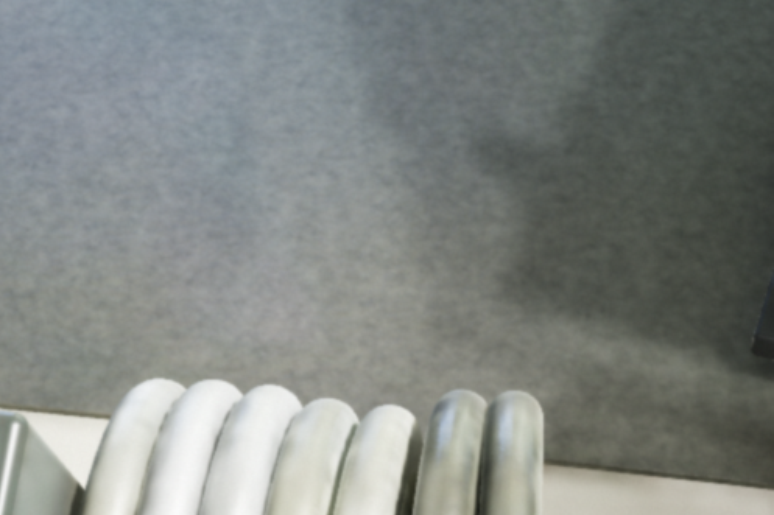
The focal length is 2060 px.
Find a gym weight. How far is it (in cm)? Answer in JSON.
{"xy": [513, 458], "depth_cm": 49.2}
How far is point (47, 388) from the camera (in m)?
1.899
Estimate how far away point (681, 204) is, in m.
2.022
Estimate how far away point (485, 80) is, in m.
2.155
